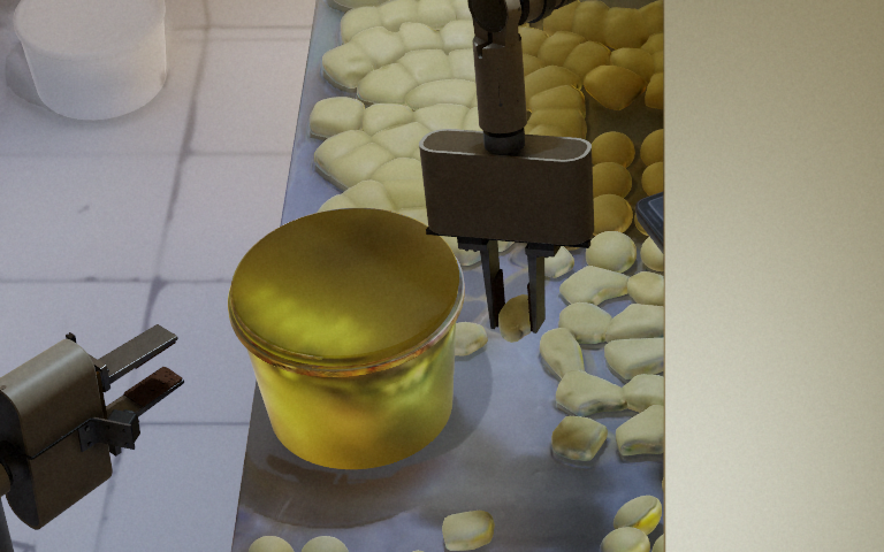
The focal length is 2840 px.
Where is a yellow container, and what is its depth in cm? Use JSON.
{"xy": [335, 289], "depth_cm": 261.8}
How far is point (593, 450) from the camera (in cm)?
264.1
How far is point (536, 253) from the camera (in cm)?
249.1
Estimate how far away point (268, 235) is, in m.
2.684
